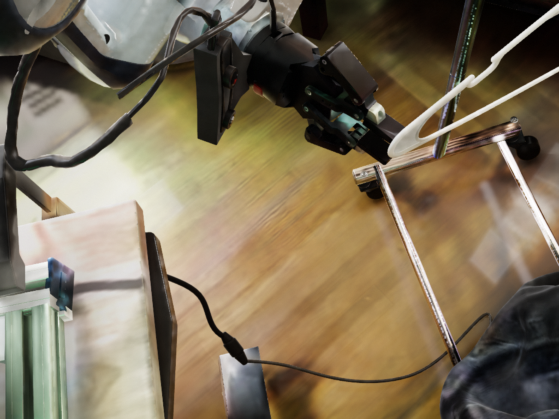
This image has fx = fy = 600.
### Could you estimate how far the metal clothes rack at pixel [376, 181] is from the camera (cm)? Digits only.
132

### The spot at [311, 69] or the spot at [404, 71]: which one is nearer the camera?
spot at [311, 69]

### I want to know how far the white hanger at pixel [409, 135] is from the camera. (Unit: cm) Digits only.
58

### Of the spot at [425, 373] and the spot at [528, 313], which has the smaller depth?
spot at [528, 313]

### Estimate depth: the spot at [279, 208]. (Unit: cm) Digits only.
138

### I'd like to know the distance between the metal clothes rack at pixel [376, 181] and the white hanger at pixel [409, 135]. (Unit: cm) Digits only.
74

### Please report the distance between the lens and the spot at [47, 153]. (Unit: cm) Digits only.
153

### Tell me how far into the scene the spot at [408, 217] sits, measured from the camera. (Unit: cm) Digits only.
134

